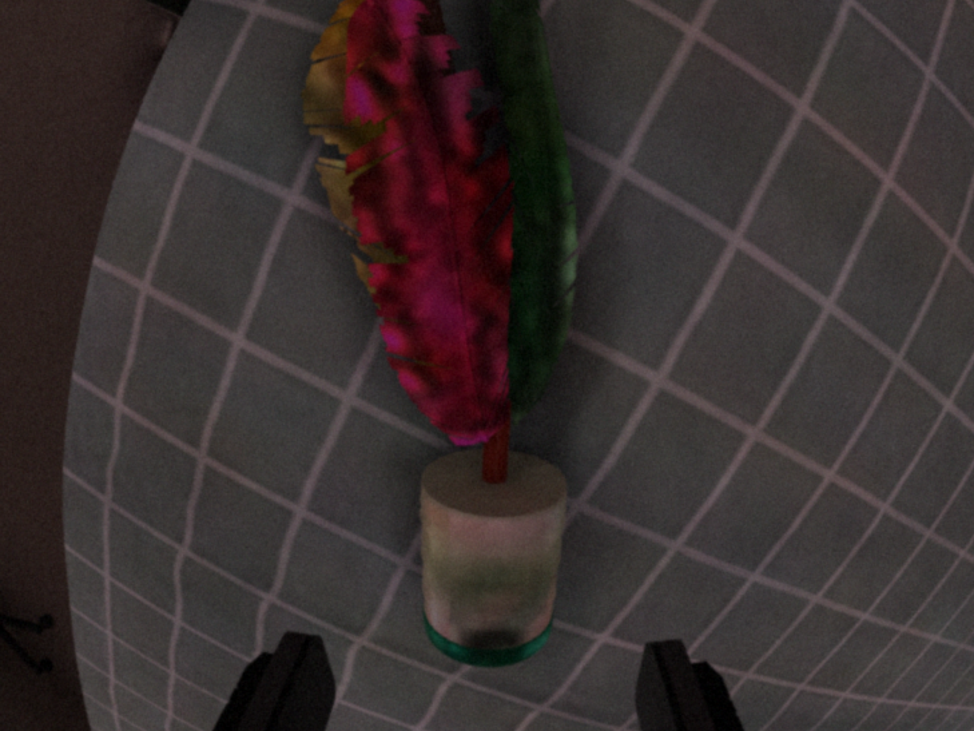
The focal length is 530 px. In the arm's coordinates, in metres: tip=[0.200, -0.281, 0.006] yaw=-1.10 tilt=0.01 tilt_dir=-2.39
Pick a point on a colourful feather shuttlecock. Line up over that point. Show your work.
Colourful feather shuttlecock: pixel (445, 283)
Spot straight below the gripper: (486, 596)
Error right in the image ≈ -0.008 m
Error up in the image ≈ 0.076 m
Image right, in the arm's axes = (cos(yaw), sin(yaw)) = (cos(-1.10), sin(-1.10)) = (0.454, -0.891)
Image up, in the arm's axes = (-sin(yaw), cos(yaw)) = (0.891, 0.454)
Move = error right × image right + error up × image up = -0.008 × (0.454, -0.891) + 0.076 × (0.891, 0.454) = (0.064, 0.042) m
Goal = tip + move = (0.200, -0.281) + (0.064, 0.042) = (0.264, -0.239) m
Length of the move = √(0.064² + 0.042²) = 0.077 m
Lined up to begin with (within 0.02 m)? 0.077 ≥ 0.02, so no
